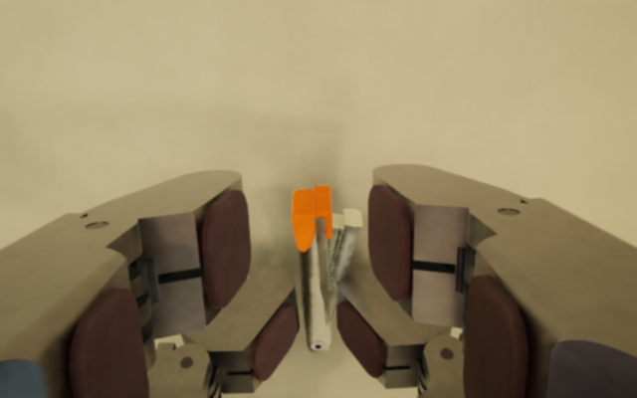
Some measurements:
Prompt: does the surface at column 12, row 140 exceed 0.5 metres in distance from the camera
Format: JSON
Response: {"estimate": false}

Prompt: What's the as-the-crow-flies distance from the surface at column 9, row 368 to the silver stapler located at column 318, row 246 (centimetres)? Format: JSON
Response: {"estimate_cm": 15.0}

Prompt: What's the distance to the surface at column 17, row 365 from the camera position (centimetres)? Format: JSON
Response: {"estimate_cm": 6.6}

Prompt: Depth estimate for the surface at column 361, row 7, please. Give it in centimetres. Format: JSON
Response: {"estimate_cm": 20.7}

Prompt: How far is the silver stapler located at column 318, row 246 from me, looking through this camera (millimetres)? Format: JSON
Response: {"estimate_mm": 210}

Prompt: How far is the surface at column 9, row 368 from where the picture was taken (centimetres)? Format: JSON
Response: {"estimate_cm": 6.5}

